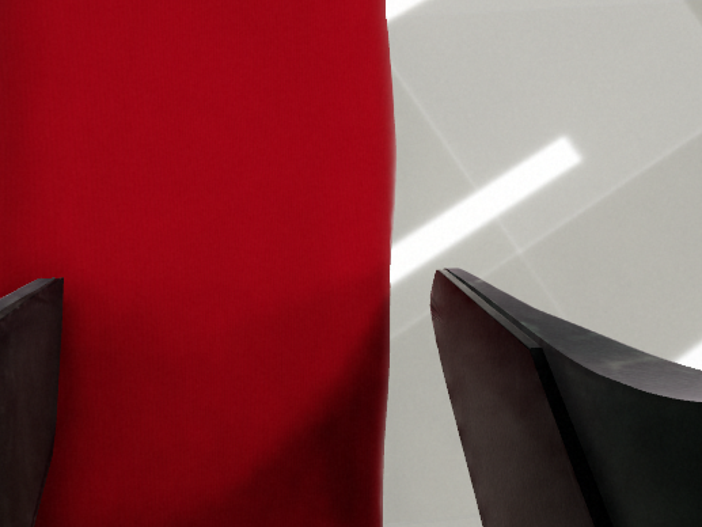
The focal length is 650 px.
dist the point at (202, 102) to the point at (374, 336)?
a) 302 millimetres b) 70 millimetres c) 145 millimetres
b

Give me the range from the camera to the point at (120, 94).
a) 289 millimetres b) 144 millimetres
b

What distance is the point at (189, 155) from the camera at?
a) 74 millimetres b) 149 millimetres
b

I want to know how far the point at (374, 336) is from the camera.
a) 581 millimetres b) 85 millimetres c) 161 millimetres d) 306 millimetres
c

